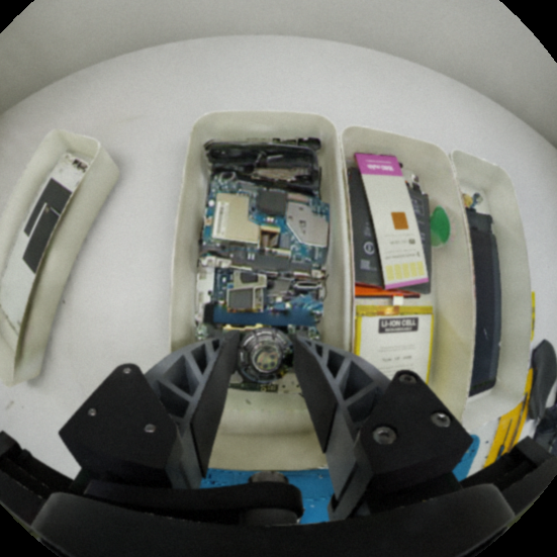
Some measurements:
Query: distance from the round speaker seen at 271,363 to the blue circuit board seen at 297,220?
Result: approx. 7.8 cm
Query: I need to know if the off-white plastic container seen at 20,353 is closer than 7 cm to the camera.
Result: no
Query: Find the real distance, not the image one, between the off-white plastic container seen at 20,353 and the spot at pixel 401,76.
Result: approx. 45.0 cm
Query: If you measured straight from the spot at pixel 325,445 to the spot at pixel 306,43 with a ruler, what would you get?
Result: approx. 33.8 cm
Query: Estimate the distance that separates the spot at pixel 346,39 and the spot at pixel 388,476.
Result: approx. 35.9 cm
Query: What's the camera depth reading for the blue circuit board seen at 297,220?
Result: approx. 13.6 cm
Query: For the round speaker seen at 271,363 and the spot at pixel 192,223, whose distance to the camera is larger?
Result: the spot at pixel 192,223
